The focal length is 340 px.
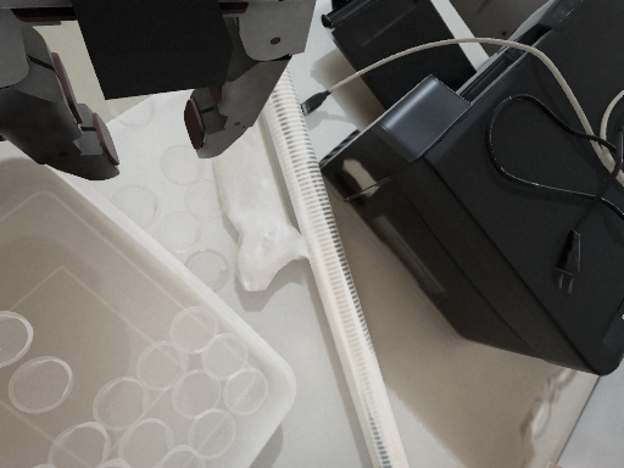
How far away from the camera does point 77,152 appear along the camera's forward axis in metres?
0.19

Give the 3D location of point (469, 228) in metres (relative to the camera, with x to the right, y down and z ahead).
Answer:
(0.139, -0.005, 0.304)

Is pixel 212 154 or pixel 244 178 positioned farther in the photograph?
pixel 244 178

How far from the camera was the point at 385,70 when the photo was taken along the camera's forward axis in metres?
0.45

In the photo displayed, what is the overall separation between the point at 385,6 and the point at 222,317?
44.6 cm

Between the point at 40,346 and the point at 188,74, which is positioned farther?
the point at 40,346

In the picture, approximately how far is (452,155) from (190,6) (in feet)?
0.83

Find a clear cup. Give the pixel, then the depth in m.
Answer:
(194, 394), 0.357 m

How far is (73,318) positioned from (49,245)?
7.4 cm

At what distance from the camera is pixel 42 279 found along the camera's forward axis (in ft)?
1.07

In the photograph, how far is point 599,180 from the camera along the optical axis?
36.2 cm

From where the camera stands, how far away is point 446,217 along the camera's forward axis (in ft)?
1.04

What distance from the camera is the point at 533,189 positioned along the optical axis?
1.075ft

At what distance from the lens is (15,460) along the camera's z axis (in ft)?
0.99

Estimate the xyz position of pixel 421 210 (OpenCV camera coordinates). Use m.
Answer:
(0.107, -0.023, 0.337)

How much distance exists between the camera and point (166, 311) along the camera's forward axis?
35.9 centimetres

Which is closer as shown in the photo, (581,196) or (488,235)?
(488,235)

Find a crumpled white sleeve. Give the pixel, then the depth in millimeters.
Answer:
(243, 163), 393 millimeters

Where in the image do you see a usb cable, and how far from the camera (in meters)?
(305, 107), 0.427 meters

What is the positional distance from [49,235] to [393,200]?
0.34 m
